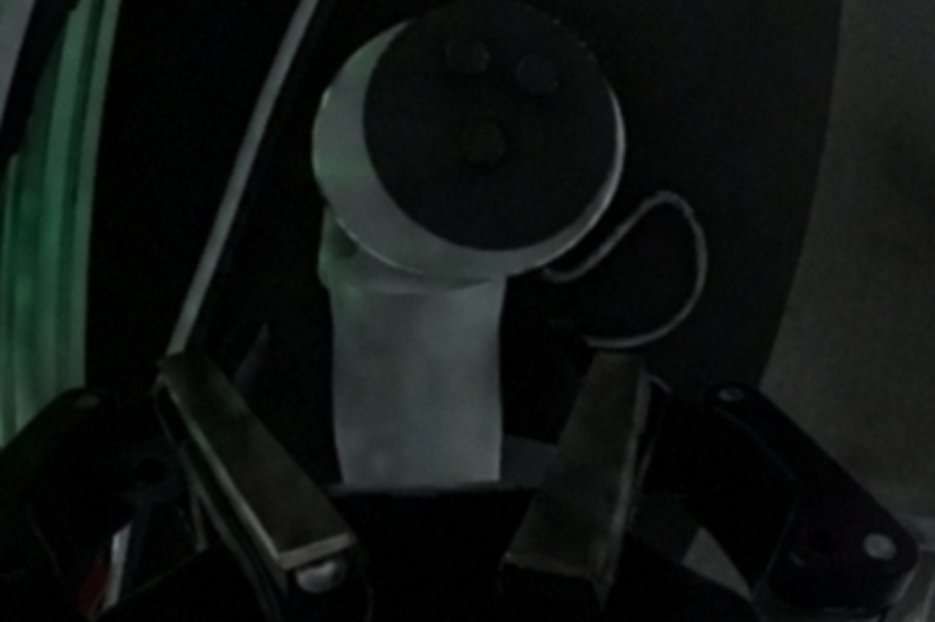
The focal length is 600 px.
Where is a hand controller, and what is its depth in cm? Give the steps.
Location: (434, 183)
Edges: (321, 249), (585, 233)
Size in pixels = sqrt((585 - 321)^2 + (249 - 233)^2) = 264 px
Actual size ≈ 6.5 cm
Distance from the camera = focal length * actual size / size in pixels = 600 * 6.5 / 264 = 14.8 cm
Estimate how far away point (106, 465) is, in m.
0.099
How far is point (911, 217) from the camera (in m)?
0.803
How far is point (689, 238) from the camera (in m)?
0.157
